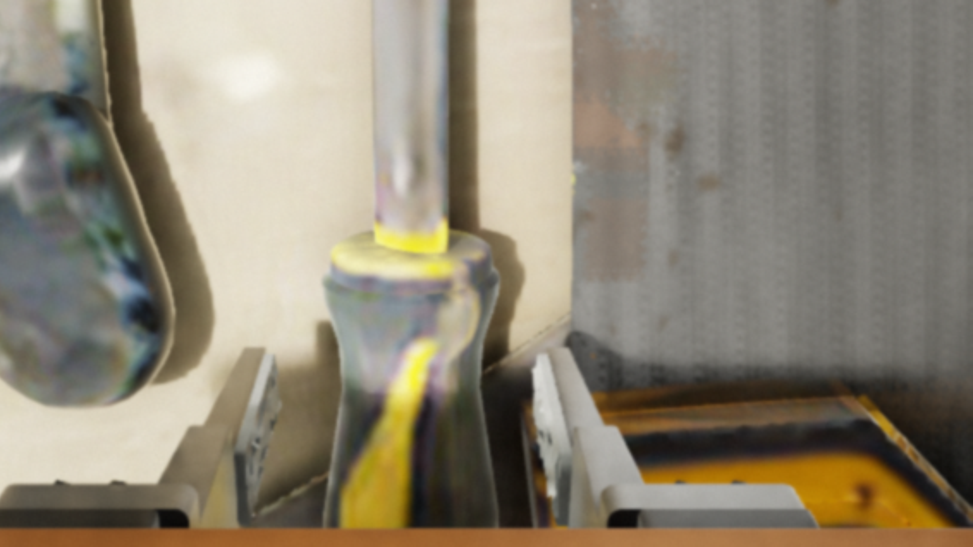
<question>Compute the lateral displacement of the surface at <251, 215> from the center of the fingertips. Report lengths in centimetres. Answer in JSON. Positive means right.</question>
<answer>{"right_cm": -3.6}</answer>
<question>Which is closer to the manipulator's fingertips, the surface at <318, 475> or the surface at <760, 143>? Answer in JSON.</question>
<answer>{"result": "surface at <318, 475>"}</answer>
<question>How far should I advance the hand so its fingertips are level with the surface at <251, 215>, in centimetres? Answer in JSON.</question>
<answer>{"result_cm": 3.8}</answer>
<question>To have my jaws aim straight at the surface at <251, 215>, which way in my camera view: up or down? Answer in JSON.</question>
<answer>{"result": "up"}</answer>
